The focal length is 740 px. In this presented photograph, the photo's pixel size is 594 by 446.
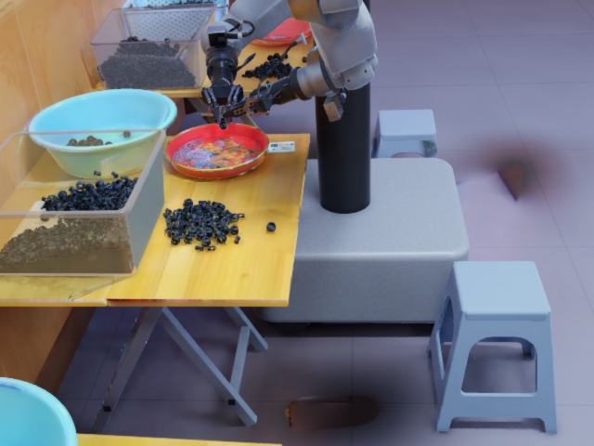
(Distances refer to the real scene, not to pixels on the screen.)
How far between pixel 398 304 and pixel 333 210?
280 mm

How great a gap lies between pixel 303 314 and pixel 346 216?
0.26 m

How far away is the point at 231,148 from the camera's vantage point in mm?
1618

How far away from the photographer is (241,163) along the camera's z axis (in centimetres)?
155.7

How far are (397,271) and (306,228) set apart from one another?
0.803 feet

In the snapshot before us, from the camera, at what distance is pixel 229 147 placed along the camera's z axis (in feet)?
5.32

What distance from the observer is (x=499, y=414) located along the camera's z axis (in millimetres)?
1524

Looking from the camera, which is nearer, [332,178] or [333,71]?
[333,71]

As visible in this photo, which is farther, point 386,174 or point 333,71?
point 386,174

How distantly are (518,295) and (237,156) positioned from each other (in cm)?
64.4

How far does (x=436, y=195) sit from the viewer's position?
187.0 centimetres

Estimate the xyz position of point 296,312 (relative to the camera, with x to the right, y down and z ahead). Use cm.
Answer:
(-0.1, 21.5, 177.4)

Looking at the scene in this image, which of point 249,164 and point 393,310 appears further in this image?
point 393,310

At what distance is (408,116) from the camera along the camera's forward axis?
2.19 m

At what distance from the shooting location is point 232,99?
162.6 cm

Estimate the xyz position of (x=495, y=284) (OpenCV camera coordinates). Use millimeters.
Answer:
(399, 124, 1492)

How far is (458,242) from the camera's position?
1.69 m
